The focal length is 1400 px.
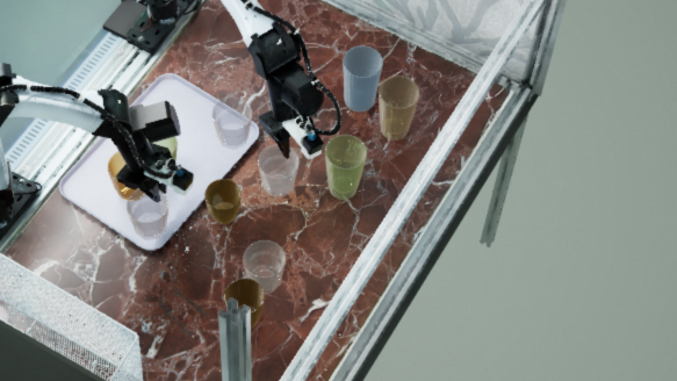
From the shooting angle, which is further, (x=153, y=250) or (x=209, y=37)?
(x=209, y=37)

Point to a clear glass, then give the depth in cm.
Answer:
(268, 159), 289.1 cm

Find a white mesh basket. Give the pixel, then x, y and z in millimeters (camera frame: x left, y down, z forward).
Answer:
[135,373], at (352, 317, 2413)

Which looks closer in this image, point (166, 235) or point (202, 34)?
point (166, 235)

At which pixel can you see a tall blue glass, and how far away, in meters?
(366, 63), 2.981 meters

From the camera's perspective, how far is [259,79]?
3.06 meters

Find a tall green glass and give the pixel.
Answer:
(346,162)

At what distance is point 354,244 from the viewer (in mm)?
2855

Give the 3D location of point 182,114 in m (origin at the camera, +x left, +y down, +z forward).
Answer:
(0.334, -0.163, 2.999)

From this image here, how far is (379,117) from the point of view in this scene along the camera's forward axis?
3.02 m

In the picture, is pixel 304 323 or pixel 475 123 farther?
pixel 475 123

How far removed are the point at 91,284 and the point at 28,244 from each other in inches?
6.30

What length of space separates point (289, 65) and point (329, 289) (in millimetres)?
457

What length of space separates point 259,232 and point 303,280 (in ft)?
0.46

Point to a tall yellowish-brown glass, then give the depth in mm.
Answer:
(397,88), 2937 mm

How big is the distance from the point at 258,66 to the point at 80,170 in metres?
0.49

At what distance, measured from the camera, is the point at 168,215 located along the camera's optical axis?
286.9cm

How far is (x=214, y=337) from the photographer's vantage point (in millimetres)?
2737

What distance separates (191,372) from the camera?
8.849 ft

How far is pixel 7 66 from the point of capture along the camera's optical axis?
2.48 meters

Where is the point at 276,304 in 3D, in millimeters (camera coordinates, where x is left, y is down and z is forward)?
(122, 228, 2778)

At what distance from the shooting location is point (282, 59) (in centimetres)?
267.6
